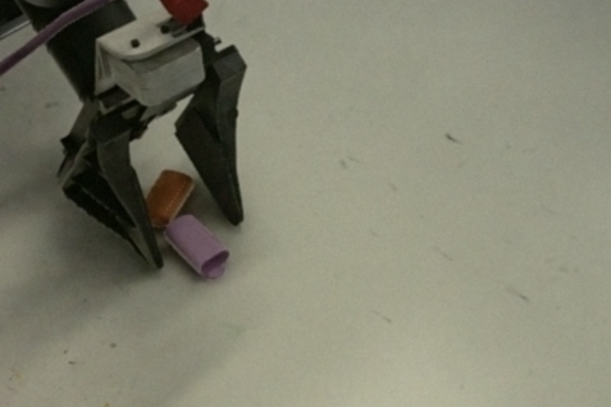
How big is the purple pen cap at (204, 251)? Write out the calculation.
Real size ≈ 4.8 cm
Edges: (173, 220), (225, 272)
Apparent size = √((225 - 173)² + (272 - 220)²) = 74 px
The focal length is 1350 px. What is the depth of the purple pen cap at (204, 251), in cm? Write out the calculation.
Distance from the camera = focal length · real size / apparent size = 1350 · 4.8 / 74 = 87.6 cm
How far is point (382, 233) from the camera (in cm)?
88.3
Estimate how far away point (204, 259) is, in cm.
83.9
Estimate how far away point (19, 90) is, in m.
0.97
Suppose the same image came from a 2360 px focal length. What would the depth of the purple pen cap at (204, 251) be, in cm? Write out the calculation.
Distance from the camera = focal length · real size / apparent size = 2360 · 4.8 / 74 = 153.1 cm
